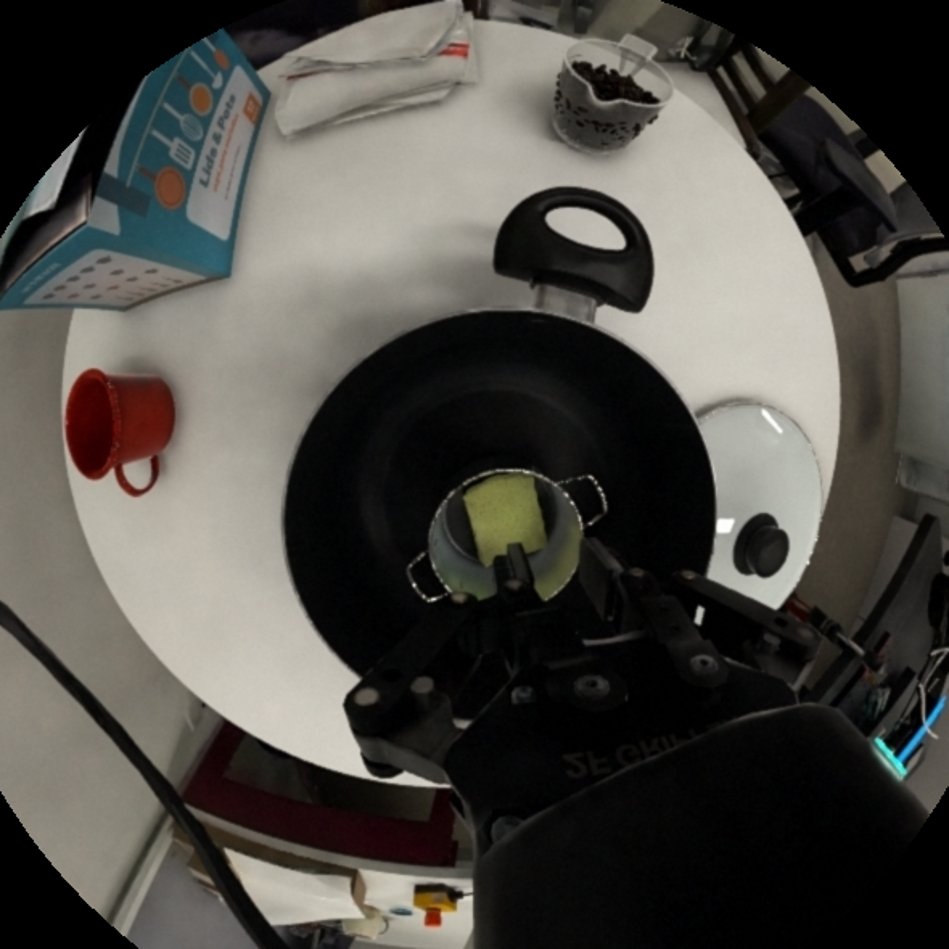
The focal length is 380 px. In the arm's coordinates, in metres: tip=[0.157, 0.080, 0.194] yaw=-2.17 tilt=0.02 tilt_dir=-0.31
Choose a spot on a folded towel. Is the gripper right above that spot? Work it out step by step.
Folded towel: at (341, 111)
Going straight down, the gripper lands at: (522, 502)
Offset right in the picture ≈ -0.127 m
Offset up in the picture ≈ 0.352 m
Picture right, in the arm's axes = (cos(yaw), sin(yaw)) = (cos(-2.17), sin(-2.17)) = (-0.564, -0.826)
Picture up, in the arm's axes = (-sin(yaw), cos(yaw)) = (0.826, -0.564)
Move = offset right × picture right + offset up × picture up = -0.127 × (-0.564, -0.826) + 0.352 × (0.826, -0.564) = (0.362, -0.094) m
Goal = tip + move = (0.157, 0.080) + (0.362, -0.094) = (0.519, -0.014) m
Distance to move = √(0.362² + (-0.094)²) = 0.374 m
Lined up (within 0.02 m)? 0.374 ≥ 0.02, so no
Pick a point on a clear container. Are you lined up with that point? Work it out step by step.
Clear container: at (563, 127)
Going straight down, the gripper lands at: (522, 502)
Offset right in the picture ≈ 0.054 m
Offset up in the picture ≈ 0.303 m
Picture right, in the arm's axes = (cos(yaw), sin(yaw)) = (cos(-2.17), sin(-2.17)) = (-0.564, -0.826)
Picture up, in the arm's axes = (-sin(yaw), cos(yaw)) = (0.826, -0.564)
Move = offset right × picture right + offset up × picture up = 0.054 × (-0.564, -0.826) + 0.303 × (0.826, -0.564) = (0.220, -0.215) m
Goal = tip + move = (0.157, 0.080) + (0.220, -0.215) = (0.377, -0.135) m
Distance to move = √(0.220² + (-0.215)²) = 0.308 m
Lined up (within 0.02 m)? 0.308 ≥ 0.02, so no
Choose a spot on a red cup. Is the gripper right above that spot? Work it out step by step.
Red cup: at (105, 423)
Going straight down, the gripper lands at: (522, 502)
Offset right in the picture ≈ -0.375 m
Offset up in the picture ≈ 0.104 m
Picture right, in the arm's axes = (cos(yaw), sin(yaw)) = (cos(-2.17), sin(-2.17)) = (-0.564, -0.826)
Picture up, in the arm's axes = (-sin(yaw), cos(yaw)) = (0.826, -0.564)
Move = offset right × picture right + offset up × picture up = -0.375 × (-0.564, -0.826) + 0.104 × (0.826, -0.564) = (0.297, 0.251) m
Goal = tip + move = (0.157, 0.080) + (0.297, 0.251) = (0.454, 0.331) m
Distance to move = √(0.297² + 0.251²) = 0.389 m
Lined up (within 0.02 m)? 0.389 ≥ 0.02, so no
